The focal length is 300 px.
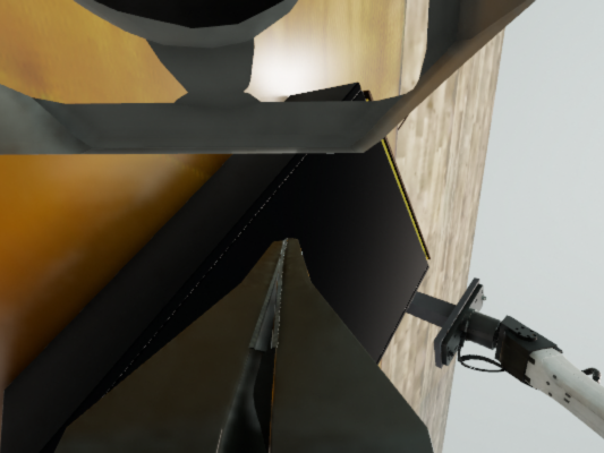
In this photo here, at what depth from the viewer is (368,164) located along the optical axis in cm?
20.5

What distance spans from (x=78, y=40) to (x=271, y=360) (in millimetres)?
171

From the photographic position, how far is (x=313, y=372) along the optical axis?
0.154 ft

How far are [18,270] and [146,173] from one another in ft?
0.246

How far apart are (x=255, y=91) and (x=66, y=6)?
0.105m

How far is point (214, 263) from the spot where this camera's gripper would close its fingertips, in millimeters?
44

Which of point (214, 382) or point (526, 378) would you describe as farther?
point (526, 378)

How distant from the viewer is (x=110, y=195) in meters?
0.163

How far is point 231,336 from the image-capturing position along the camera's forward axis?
0.056 m

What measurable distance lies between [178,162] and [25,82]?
7.3cm

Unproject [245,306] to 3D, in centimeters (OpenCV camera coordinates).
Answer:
(-1.3, 1.8, 6.6)

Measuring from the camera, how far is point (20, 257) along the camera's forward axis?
144mm

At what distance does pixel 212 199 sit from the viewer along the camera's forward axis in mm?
174

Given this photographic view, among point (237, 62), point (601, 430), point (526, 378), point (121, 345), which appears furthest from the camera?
point (526, 378)

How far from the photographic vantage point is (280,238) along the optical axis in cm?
16.3

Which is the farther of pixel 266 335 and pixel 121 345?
pixel 121 345

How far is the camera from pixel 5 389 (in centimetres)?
14.9

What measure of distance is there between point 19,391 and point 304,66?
0.262 meters

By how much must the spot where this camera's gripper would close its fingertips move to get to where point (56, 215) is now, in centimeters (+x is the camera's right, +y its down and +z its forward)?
(-11.7, -1.5, 3.6)

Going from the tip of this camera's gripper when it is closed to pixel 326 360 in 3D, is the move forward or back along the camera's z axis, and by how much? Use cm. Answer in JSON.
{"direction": "back", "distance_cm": 6.4}

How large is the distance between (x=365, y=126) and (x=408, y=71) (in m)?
1.905

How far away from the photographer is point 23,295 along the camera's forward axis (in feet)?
0.482

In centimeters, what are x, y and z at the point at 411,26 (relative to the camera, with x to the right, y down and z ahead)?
(58.7, -106.6, 156.6)

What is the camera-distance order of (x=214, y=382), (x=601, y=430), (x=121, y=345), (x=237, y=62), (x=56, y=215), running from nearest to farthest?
(x=237, y=62), (x=214, y=382), (x=121, y=345), (x=56, y=215), (x=601, y=430)

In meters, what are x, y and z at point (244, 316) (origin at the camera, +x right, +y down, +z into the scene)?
(-0.012, 0.019, 0.062)

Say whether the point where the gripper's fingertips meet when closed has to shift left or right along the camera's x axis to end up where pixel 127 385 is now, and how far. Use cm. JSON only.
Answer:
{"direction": "left", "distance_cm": 2.0}

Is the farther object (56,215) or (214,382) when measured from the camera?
(56,215)
